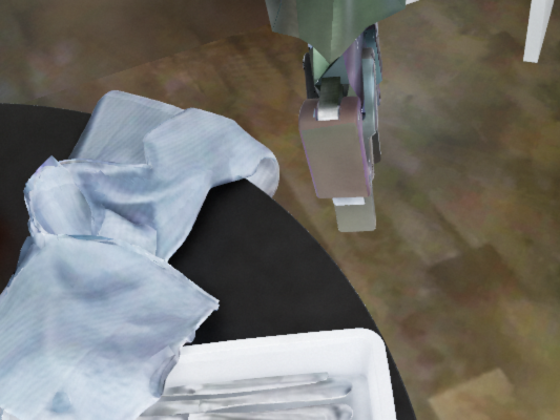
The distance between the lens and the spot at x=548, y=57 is 207.3 cm.
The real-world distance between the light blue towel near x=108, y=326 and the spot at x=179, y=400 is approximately 8.0 cm.
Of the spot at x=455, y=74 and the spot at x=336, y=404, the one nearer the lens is the spot at x=336, y=404.
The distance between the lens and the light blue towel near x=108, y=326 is 61.8 cm.
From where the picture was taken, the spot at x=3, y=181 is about 83.7 cm away.
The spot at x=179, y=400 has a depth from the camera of 62.8 cm.
